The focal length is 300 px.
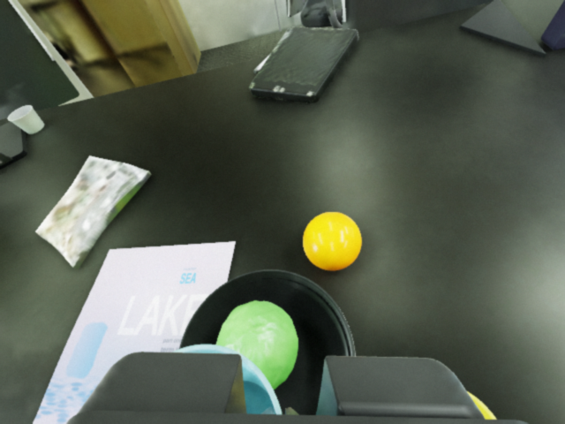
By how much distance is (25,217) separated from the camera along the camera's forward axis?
612mm

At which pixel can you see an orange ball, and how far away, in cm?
(327,238), 37.1 cm

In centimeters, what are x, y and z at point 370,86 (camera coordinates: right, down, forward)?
(18.4, -26.4, 63.3)

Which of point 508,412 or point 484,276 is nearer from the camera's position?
point 508,412

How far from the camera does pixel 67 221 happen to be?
54.4 centimetres

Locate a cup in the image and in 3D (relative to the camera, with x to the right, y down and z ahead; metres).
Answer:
[30,124], at (-0.664, -0.232, 0.795)

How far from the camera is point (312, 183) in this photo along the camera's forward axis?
1.666ft

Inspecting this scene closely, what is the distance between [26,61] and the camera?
1.138 metres

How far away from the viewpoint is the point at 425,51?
66.5 cm

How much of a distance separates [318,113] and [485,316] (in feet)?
1.472

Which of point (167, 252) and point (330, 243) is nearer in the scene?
point (330, 243)

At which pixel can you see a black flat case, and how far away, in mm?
[316,60], 695 mm

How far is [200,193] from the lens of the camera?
0.549 m

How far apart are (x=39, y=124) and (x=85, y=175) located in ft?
1.111

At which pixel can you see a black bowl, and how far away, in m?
(309, 290), 0.316 m

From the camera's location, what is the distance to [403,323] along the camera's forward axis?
35.2 centimetres

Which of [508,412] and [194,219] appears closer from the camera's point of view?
[508,412]

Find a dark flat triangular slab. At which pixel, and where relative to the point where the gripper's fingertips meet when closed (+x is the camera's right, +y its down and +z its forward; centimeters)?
[494, 27], offset (45.9, -49.1, 51.0)

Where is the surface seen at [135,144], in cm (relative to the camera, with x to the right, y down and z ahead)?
(-33.4, -15.3, 68.5)

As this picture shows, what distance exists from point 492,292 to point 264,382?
335 mm

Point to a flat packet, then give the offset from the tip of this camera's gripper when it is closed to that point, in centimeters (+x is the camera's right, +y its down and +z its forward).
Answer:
(119,185), offset (-31.2, -14.4, 44.1)

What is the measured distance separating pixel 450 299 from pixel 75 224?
0.591 meters

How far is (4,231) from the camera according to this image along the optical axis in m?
0.599
